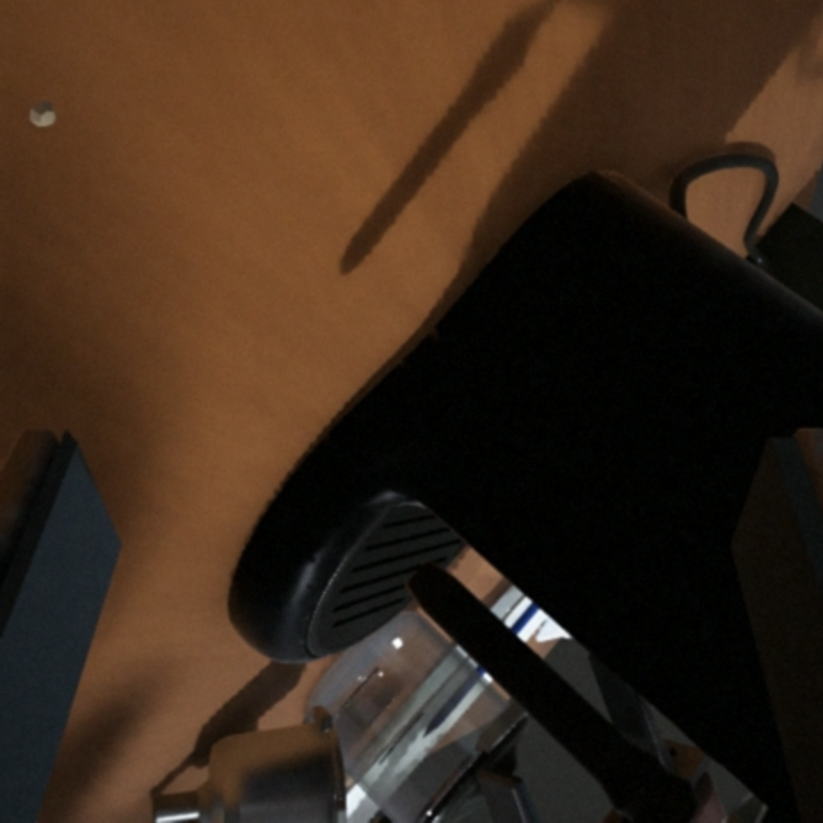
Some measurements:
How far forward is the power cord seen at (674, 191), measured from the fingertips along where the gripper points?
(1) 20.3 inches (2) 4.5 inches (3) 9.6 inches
3
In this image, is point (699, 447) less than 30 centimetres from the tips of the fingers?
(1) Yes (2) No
1
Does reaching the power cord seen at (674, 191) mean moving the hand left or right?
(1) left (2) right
2
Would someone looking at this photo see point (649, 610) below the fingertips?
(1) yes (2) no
1
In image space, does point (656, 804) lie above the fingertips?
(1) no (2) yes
1
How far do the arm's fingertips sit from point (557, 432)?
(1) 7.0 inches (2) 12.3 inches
1
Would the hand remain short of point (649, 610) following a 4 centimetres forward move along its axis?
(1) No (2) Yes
2
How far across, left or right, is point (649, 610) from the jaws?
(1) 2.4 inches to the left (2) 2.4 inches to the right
2
